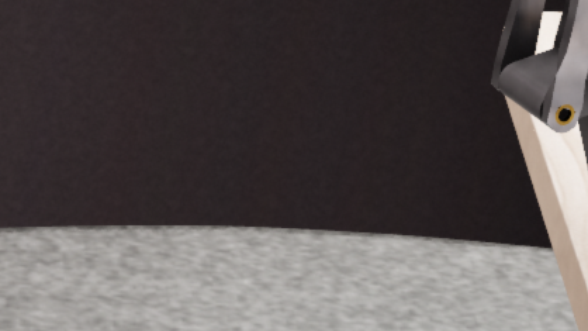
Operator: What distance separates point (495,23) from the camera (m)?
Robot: Around 2.39m.
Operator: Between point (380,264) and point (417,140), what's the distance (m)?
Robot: Around 0.09m.
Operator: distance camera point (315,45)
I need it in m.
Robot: Around 2.37m.
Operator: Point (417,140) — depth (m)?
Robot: Around 2.40m.
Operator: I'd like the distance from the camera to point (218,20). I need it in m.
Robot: Around 2.35m.
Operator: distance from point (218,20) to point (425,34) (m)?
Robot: Around 0.14m.
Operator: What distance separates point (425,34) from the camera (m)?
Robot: Around 2.38m.
